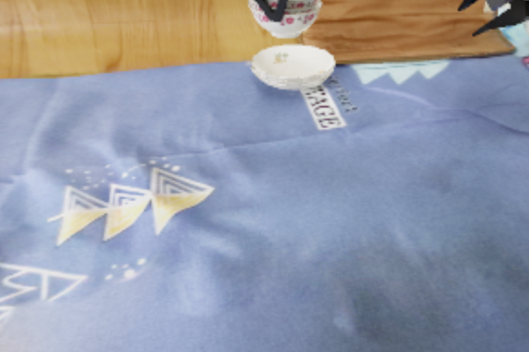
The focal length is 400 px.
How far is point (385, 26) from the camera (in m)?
0.68
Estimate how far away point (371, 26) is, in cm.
67.3
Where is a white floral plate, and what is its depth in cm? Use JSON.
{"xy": [311, 62], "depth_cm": 57.9}
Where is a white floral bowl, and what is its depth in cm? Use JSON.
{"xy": [296, 26], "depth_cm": 47.5}
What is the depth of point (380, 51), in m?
0.64
